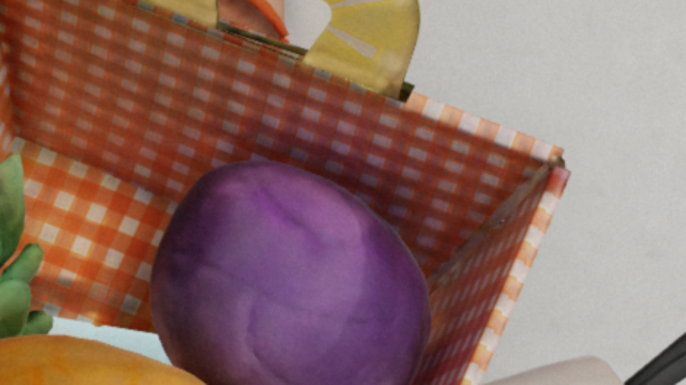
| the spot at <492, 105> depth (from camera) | 137 centimeters |
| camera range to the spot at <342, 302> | 127 centimeters |
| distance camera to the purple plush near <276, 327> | 127 centimeters |
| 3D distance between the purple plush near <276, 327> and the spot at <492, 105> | 14 centimeters |
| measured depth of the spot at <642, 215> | 136 centimeters |
